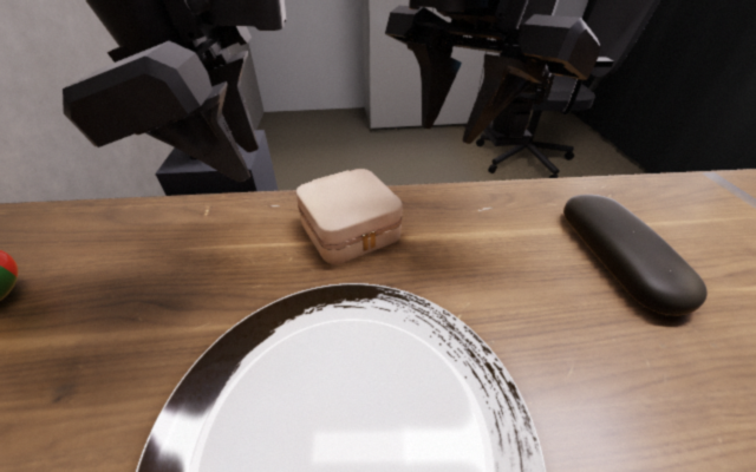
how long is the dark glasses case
My estimate is 0.161 metres.
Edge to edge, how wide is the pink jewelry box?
Roughly 0.109 metres.
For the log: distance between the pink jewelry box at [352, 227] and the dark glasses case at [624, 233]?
About 0.282 metres apart.
